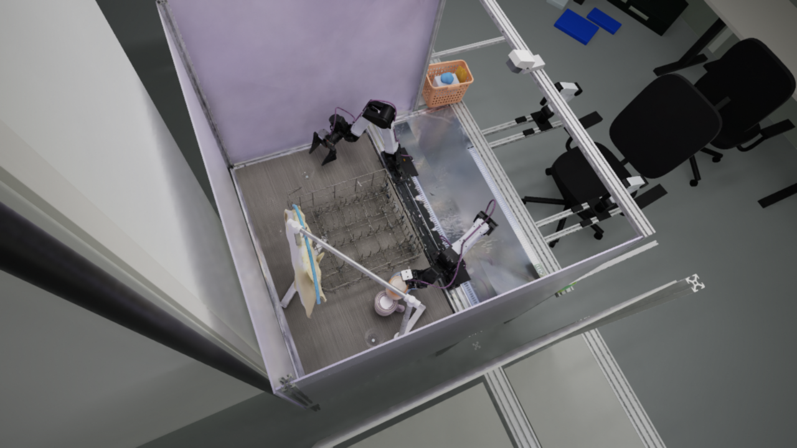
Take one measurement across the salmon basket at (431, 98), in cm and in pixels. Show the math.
Actual span ≈ 23.4 cm
Opposite edges: (443, 61), (450, 103)
Apparent span = √((450 − 443)² + (103 − 61)²) = 43 px
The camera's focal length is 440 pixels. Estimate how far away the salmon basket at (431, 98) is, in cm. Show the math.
Distance from the camera = focal length × actual span / apparent span = 440 × 23.4 / 43 = 239.4 cm
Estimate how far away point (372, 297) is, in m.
2.024
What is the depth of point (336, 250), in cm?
151.5
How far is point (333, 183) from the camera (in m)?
2.237
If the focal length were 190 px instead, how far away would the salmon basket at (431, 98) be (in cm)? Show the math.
Distance from the camera = focal length × actual span / apparent span = 190 × 23.4 / 43 = 103.4 cm
